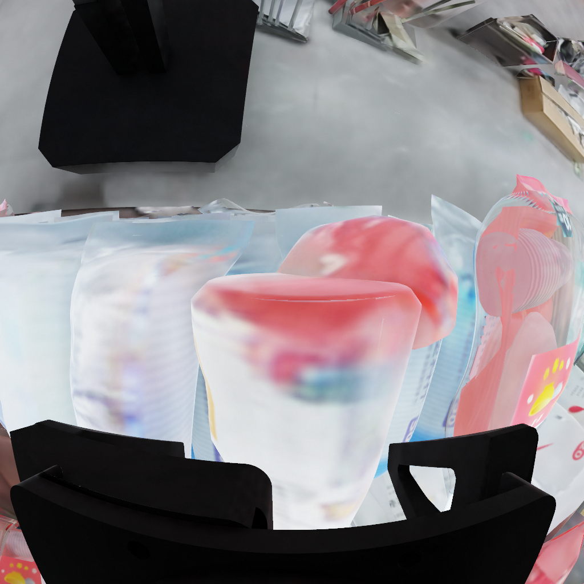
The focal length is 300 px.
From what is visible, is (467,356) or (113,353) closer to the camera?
(113,353)

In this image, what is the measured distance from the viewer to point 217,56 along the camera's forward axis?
0.631 meters

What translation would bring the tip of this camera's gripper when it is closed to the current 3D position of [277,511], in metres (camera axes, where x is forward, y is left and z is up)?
(0.016, 0.006, -0.048)

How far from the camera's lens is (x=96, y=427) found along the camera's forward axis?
114mm

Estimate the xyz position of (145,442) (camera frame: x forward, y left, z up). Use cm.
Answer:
(9.1, 5.4, -5.6)

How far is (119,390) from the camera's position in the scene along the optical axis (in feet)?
0.365

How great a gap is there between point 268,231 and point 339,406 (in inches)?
7.14

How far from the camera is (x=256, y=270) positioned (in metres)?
0.203

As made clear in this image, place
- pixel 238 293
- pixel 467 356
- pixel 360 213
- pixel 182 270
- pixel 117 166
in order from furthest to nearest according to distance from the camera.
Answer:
pixel 117 166 > pixel 467 356 > pixel 360 213 > pixel 182 270 > pixel 238 293

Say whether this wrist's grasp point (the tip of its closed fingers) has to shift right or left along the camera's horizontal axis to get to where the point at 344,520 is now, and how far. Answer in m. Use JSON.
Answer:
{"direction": "right", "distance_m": 0.036}

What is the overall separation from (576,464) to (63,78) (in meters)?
1.483

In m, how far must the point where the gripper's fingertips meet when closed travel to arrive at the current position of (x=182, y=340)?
0.075

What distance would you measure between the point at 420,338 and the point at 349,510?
0.373 ft

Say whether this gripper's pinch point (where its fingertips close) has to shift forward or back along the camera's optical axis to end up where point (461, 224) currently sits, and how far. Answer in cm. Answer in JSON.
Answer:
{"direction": "forward", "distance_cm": 10.7}

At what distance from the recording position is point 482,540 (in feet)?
0.092

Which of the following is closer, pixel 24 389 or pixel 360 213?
pixel 24 389

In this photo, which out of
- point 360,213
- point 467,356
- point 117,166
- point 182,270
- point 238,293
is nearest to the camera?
point 238,293

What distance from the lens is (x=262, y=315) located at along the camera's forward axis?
94 mm

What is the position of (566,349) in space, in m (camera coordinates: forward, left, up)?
(0.159, -0.214, -0.045)

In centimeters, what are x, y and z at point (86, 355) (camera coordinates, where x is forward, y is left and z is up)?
(10.8, 9.0, -2.8)

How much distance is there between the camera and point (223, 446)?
13.3 cm

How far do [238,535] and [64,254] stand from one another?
17.9 cm

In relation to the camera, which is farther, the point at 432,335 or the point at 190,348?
the point at 190,348

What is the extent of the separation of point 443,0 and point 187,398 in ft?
4.679

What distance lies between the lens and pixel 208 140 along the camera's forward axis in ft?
2.290

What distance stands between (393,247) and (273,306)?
75mm

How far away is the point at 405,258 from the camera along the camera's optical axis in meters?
0.132
